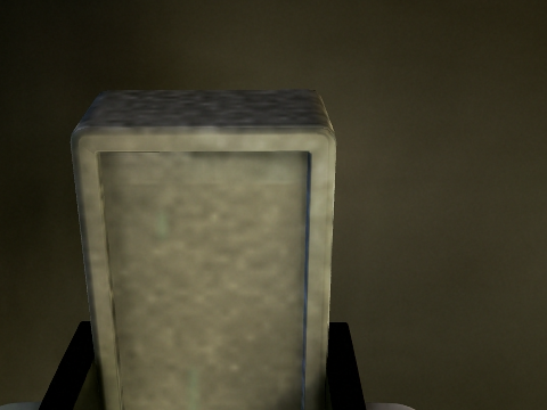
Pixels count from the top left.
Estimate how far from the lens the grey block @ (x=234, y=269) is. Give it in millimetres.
146
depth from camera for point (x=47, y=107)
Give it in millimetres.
203
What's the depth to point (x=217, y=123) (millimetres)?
133
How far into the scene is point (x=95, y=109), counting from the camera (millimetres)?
141
